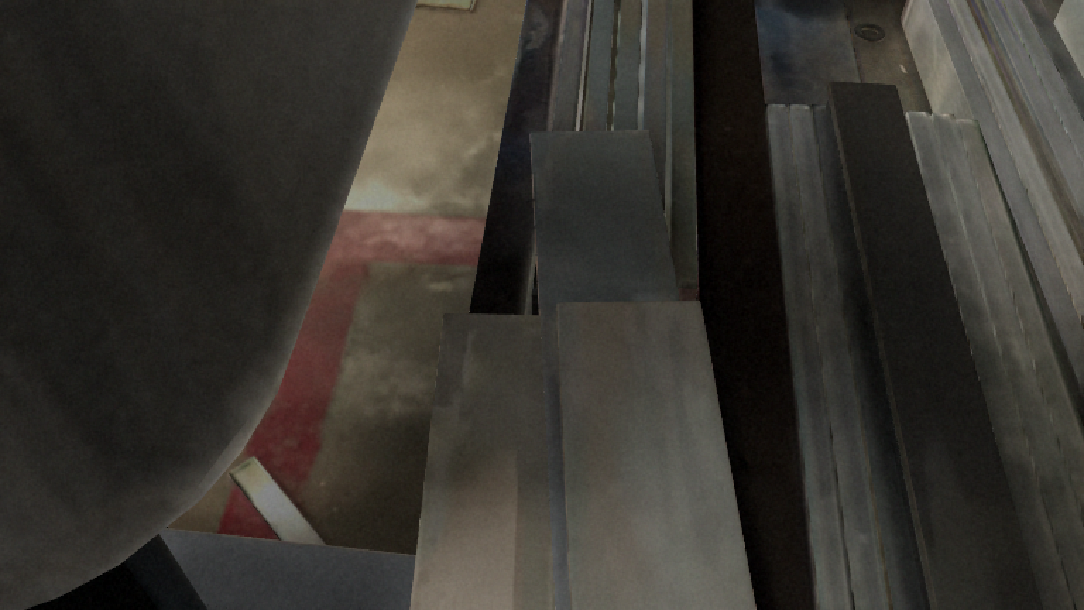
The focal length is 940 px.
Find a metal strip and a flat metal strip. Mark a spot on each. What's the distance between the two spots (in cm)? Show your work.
Metal strip: pixel (480, 549), depth ≈ 25.8 cm
Flat metal strip: pixel (651, 452), depth ≈ 27.3 cm
Gap in the image plane ≈ 5.4 cm
Depth gap = 27.3 - 25.8 = 1.5 cm
Straight-line distance = √(gap in the image plane² + depth gap²) = √(5.4² + 1.5²) = 5.6 cm
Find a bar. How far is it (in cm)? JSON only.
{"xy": [833, 341], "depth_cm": 32.6}
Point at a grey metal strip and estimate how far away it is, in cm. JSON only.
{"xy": [974, 520], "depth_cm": 27.1}
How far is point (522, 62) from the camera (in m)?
0.480
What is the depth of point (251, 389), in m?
0.091
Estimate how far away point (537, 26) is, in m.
0.502
